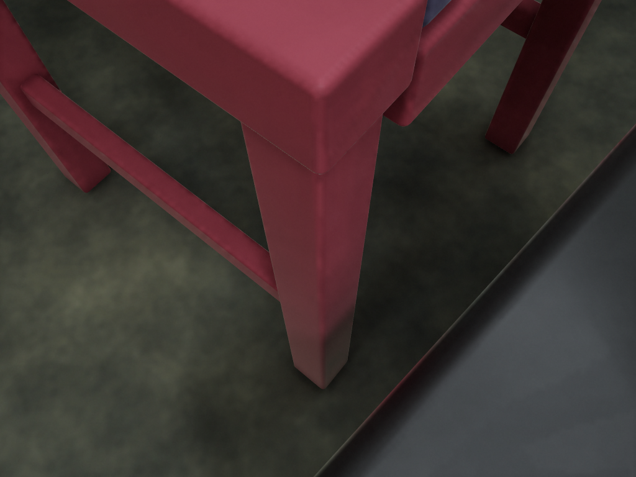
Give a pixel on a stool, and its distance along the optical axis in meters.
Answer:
(323, 163), 0.182 meters

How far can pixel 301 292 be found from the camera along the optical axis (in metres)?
0.34

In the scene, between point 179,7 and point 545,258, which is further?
point 545,258

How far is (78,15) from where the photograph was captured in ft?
2.57

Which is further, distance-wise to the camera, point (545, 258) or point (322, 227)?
point (545, 258)

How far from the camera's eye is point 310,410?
563 millimetres

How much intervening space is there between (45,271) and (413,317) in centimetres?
39.5

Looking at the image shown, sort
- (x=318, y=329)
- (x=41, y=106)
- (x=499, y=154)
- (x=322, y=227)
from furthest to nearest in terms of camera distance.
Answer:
(x=499, y=154), (x=41, y=106), (x=318, y=329), (x=322, y=227)

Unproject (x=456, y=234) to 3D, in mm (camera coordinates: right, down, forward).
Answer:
(152, -4, 640)

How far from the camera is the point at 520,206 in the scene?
653 millimetres

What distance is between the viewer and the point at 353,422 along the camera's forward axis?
55.7cm

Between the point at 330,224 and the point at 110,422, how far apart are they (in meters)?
0.42

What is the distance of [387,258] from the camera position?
0.63 m

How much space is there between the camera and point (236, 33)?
0.521 feet

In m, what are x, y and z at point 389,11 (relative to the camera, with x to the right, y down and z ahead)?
(0.020, -0.063, 0.161)

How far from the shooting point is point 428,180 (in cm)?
66.9

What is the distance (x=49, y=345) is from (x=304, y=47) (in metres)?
0.54

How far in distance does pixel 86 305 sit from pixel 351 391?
0.29m
